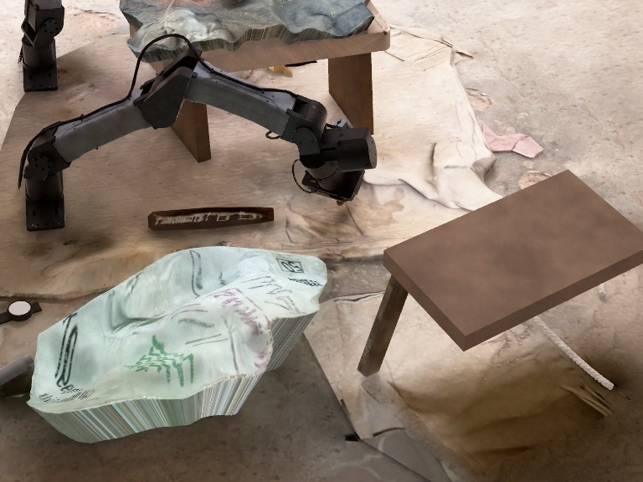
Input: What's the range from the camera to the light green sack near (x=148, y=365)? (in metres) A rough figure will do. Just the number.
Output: 2.2
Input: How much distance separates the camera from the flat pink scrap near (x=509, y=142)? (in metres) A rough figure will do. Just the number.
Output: 2.9
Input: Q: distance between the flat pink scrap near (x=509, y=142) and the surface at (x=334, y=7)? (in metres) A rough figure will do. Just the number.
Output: 0.4
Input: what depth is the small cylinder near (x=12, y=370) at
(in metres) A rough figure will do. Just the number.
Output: 2.3
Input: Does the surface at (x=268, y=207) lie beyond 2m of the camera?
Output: Yes.
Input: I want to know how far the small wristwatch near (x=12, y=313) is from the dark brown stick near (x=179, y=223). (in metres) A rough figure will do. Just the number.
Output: 0.4
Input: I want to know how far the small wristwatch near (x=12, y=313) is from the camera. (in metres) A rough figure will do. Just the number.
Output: 2.5
